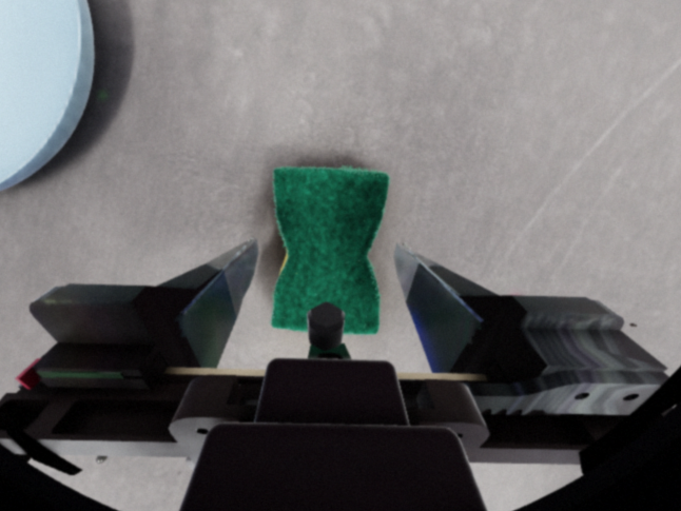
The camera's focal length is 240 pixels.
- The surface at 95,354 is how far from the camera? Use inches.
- 2.4 inches
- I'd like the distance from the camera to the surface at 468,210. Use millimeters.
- 168 millimeters
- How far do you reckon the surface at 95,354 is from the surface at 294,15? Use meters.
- 0.204 meters
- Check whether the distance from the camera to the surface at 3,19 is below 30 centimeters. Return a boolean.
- true
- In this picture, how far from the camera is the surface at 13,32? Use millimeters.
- 125 millimeters
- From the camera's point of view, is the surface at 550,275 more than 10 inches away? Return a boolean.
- false
